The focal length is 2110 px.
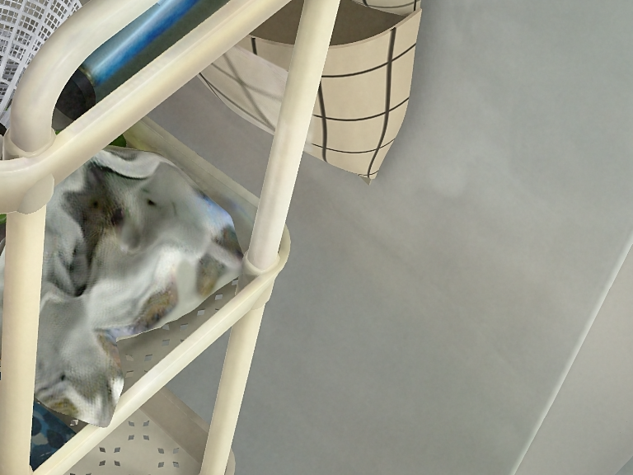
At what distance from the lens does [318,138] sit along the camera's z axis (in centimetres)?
111.6

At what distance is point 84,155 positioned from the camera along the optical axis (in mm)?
823

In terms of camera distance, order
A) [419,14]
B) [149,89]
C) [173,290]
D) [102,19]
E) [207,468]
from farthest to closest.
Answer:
[207,468]
[173,290]
[419,14]
[149,89]
[102,19]

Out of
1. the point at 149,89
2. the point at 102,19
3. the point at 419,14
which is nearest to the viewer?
the point at 102,19

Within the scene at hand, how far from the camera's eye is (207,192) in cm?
116.2

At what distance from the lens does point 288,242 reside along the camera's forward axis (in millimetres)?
1129

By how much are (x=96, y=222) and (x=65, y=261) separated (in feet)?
0.09

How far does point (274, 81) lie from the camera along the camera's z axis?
1.07 meters

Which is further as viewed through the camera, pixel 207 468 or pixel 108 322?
pixel 207 468

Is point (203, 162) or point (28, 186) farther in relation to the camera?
point (203, 162)

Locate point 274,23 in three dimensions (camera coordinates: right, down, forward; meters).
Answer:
(-0.023, -0.117, 1.156)

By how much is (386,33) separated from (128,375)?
461mm

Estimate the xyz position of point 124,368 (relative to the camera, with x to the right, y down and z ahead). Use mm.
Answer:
(-102, 69, 1124)

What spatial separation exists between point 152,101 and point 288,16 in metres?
0.31

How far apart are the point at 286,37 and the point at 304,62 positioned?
0.646 ft

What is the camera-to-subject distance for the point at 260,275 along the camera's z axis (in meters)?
1.12

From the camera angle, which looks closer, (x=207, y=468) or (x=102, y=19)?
(x=102, y=19)

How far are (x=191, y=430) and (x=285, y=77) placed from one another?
40.8cm

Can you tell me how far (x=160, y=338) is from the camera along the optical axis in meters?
1.14

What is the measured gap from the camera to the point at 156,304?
3.606ft

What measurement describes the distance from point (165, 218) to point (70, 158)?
32.2 cm

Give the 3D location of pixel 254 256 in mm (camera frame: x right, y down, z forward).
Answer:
(-33, 10, 1109)

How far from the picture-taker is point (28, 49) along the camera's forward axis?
814 mm
